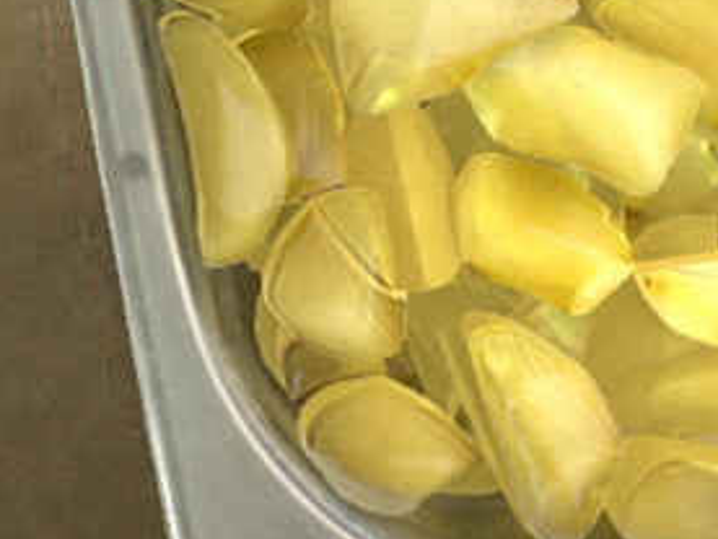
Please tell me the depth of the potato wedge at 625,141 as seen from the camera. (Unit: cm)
around 18.6 cm
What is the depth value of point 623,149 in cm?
around 18.6 cm
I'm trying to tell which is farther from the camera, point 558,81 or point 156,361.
point 558,81
